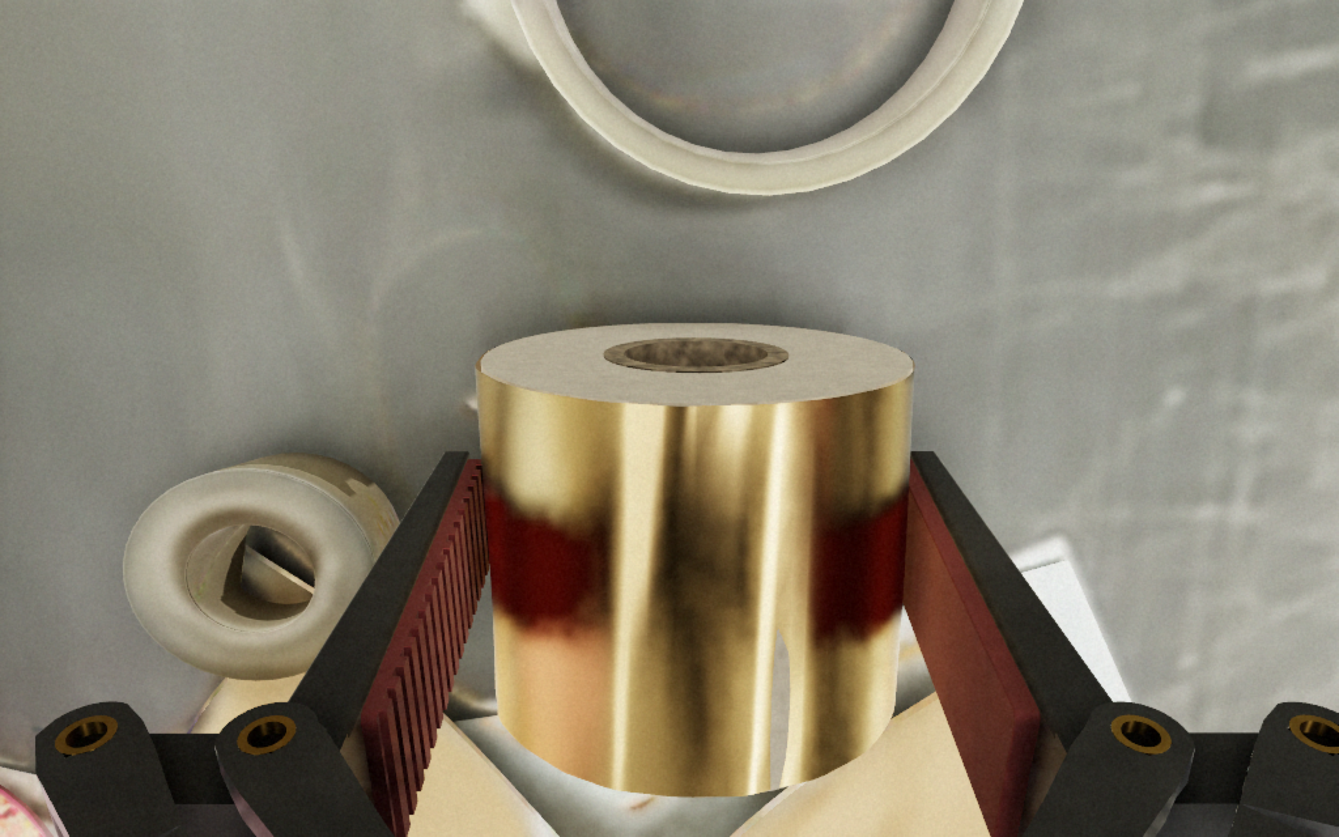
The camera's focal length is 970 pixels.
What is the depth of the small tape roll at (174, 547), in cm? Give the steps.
Actual span: about 4.6 cm
Opposite edges: (181, 660), (311, 454)
Apparent span = sqrt((311 - 181)^2 + (660 - 454)^2) = 244 px
Depth = focal length * actual span / apparent span = 970 * 4.6 / 244 = 18.3 cm
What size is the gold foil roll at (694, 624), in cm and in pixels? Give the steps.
Actual span: about 8.4 cm
Opposite edges: (694, 323), (694, 797)
Apparent span = 797 - 323 = 474 px
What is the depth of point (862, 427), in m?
0.14
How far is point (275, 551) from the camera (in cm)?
21.7
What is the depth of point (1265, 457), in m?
0.21
